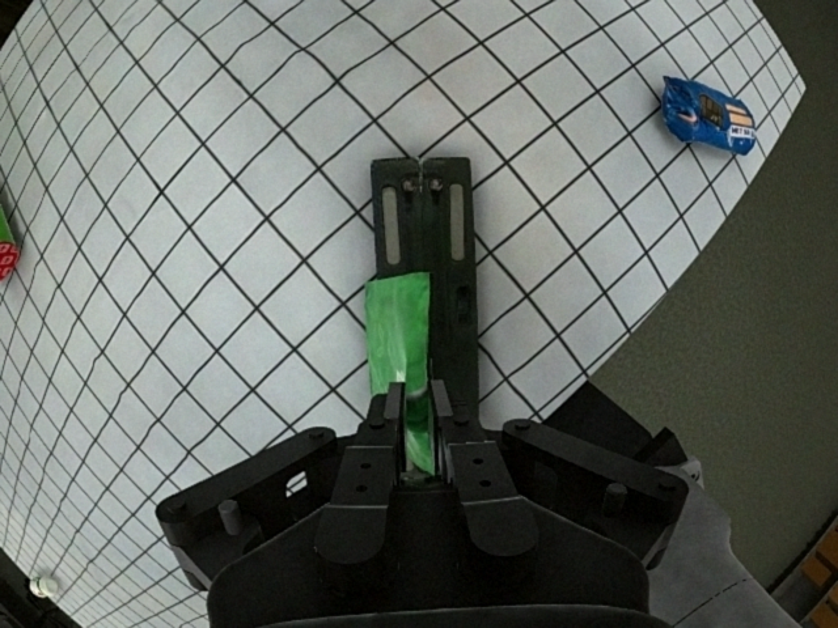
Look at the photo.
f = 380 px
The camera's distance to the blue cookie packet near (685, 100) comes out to 7.4 in.
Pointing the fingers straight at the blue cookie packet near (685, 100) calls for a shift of 7.3 in to the right and 7.0 in up.
